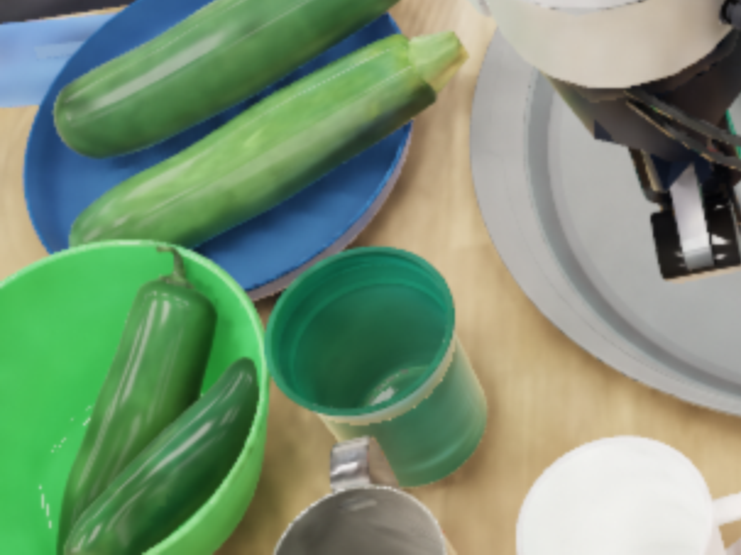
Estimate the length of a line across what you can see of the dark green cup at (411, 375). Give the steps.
Physical size ≈ 10.0 cm
Opposite edges: (299, 276), (481, 438)
Apparent size = √((481 - 299)² + (438 - 276)²) = 244 px
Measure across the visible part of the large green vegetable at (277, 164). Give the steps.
Physical size ≈ 4.3 cm
Opposite edges: (245, 110), (295, 195)
Apparent size = √((295 - 245)² + (195 - 110)²) = 99 px
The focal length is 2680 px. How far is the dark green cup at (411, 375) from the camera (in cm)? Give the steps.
Distance = focal length · physical size / apparent size = 2680 · 10.0 / 244 = 109.8 cm
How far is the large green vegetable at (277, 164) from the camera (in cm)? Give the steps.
Distance = focal length · physical size / apparent size = 2680 · 4.3 / 99 = 116.4 cm
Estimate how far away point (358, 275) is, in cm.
107.3
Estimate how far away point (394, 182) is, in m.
1.17
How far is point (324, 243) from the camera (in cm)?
116.7
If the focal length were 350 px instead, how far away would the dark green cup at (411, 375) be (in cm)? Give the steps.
Distance = focal length · physical size / apparent size = 350 · 10.0 / 244 = 14.3 cm
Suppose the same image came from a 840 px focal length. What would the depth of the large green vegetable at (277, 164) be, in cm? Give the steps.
Distance = focal length · physical size / apparent size = 840 · 4.3 / 99 = 36.5 cm
